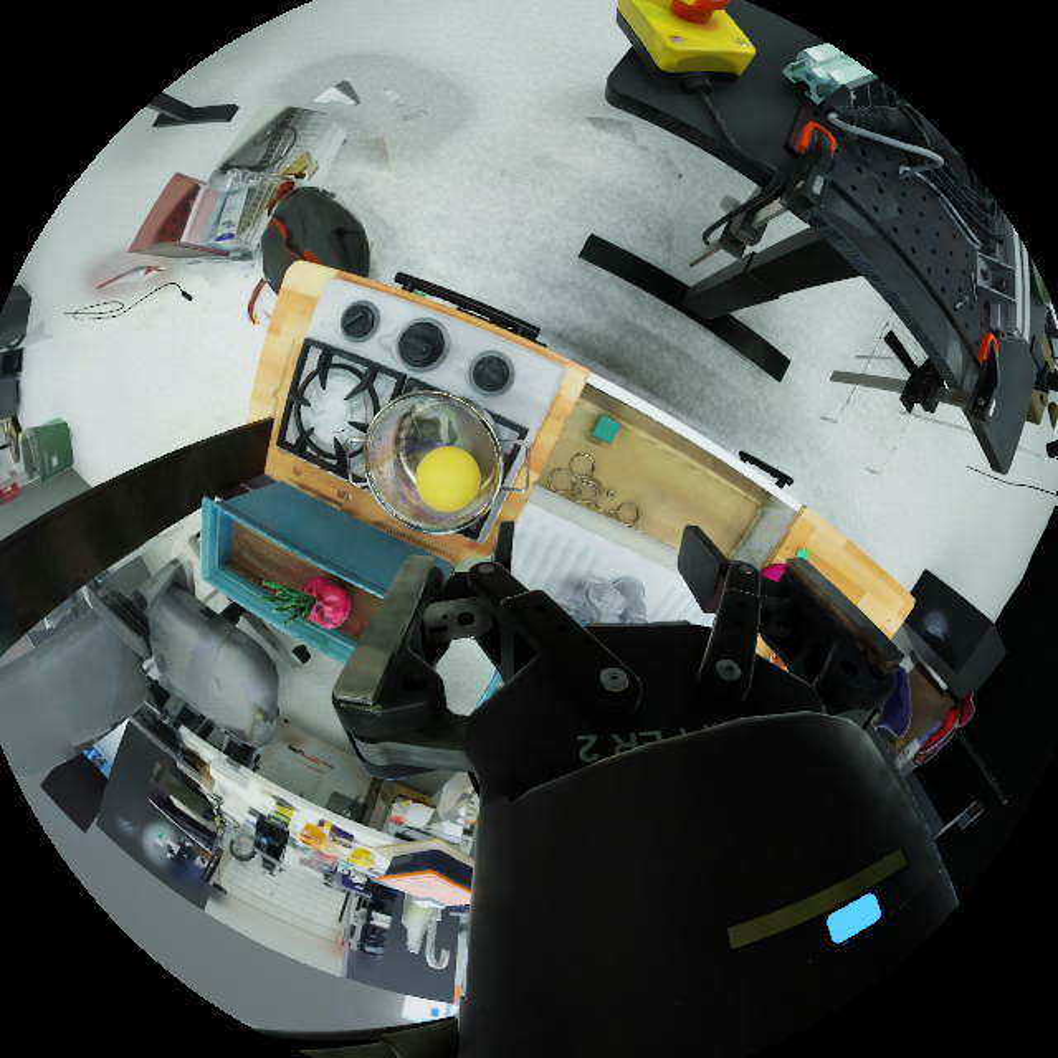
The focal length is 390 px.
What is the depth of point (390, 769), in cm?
7.5
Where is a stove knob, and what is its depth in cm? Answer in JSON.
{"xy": [415, 341], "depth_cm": 34.4}
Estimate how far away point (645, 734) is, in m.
0.066
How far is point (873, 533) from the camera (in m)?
1.010
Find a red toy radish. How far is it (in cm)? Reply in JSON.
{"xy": [311, 597], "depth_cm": 30.4}
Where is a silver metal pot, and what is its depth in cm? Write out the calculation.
Position in the image: (428, 427)
Edge pixels: (376, 411), (492, 507)
Size in pixels = √((492 − 376)² + (507 − 411)²) = 151 px
True size ≈ 13.2 cm
Distance from the camera = focal length × true size / size in pixels = 390 × 13.2 / 151 = 34.1 cm
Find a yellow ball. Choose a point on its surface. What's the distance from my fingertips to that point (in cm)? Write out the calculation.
Where the fingertips would meet: pixel (597, 535), depth ≈ 17.3 cm
Yellow ball: pixel (437, 478), depth ≈ 33.4 cm
Ahead = object depth − fingertip depth = 33.4 − 17.3 = 16.1 cm
Right of the fingertips ≈ -11.0 cm
Down from the fingertips ≈ -4.7 cm
Total distance = √(ahead² + right² + down²) = √(16.1² + (-11.0)² + (-4.7)²) = 20.1 cm
